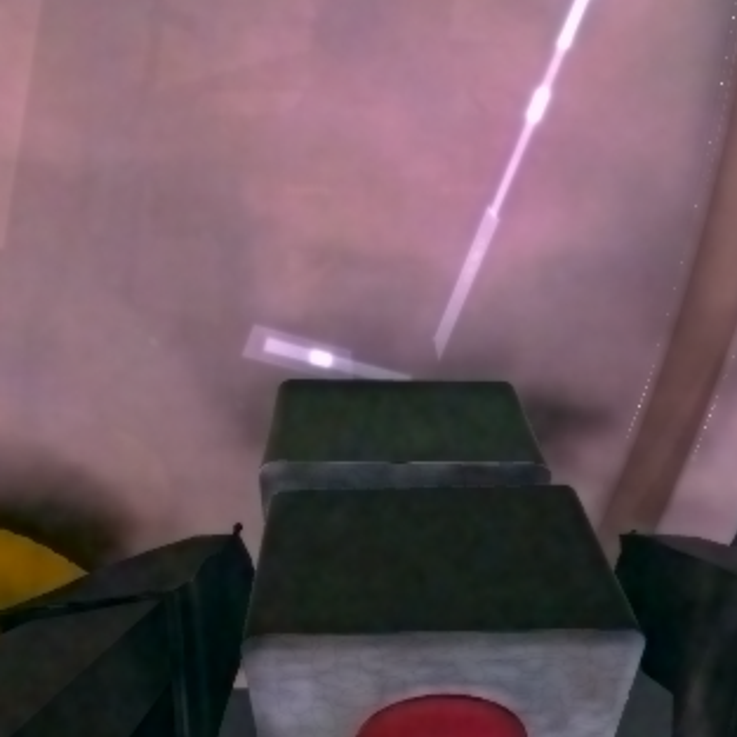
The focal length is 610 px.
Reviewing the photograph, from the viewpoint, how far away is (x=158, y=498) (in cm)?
10.4

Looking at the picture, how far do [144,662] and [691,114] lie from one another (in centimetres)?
8.6

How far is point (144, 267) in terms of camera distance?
86mm

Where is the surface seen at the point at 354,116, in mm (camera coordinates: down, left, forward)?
(-30, 2, 78)

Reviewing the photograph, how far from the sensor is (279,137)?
0.257 feet

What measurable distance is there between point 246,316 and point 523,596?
0.178 feet

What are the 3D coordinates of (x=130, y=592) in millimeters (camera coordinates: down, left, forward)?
(21, 22, 55)

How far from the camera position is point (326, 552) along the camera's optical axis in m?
0.063

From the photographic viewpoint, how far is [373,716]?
5.9 cm

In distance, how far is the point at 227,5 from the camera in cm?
7.2

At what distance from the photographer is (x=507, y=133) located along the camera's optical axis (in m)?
0.079

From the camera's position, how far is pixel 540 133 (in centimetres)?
7.9

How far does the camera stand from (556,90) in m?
0.077

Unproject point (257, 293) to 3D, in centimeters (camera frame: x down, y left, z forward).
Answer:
(-1.0, 1.6, 8.8)
